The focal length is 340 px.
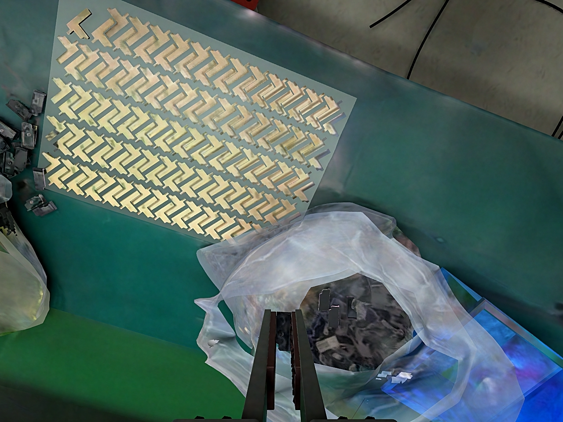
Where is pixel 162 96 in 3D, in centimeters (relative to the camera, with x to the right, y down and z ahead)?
(-10.2, -9.8, 28.9)

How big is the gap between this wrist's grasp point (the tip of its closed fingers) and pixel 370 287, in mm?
125

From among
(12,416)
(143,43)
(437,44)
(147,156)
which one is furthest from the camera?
(437,44)

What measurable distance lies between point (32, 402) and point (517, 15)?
131.5cm

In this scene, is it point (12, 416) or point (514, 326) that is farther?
point (12, 416)

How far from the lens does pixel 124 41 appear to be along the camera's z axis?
274 millimetres

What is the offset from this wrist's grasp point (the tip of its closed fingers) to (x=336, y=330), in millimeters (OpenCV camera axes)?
(50, 44, 119)

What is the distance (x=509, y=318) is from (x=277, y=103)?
0.266 meters

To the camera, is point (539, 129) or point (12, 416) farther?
point (539, 129)

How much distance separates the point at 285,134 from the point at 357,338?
0.197 metres

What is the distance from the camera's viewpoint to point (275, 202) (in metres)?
0.324

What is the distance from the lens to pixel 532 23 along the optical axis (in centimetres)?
91.5

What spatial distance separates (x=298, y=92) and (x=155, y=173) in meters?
0.149

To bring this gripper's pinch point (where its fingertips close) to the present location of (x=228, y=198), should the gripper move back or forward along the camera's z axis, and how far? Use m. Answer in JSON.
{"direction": "forward", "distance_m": 0.130}

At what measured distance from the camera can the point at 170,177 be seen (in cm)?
31.4

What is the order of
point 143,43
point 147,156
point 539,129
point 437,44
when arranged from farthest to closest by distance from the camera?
1. point 539,129
2. point 437,44
3. point 147,156
4. point 143,43

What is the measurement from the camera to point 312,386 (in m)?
0.124

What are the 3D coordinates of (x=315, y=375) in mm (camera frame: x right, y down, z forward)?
(13, 64, 131)

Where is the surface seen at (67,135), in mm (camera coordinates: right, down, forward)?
(-190, -67, 300)

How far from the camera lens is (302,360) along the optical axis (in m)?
0.141

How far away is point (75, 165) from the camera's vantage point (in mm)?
309

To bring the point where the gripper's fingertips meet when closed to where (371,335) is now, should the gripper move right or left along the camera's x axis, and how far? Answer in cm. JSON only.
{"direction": "right", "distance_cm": 8.1}

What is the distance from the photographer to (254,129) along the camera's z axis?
30.0cm

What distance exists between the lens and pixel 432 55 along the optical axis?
940 mm

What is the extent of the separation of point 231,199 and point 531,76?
1.059 meters

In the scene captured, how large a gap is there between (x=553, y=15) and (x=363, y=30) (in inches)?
19.99
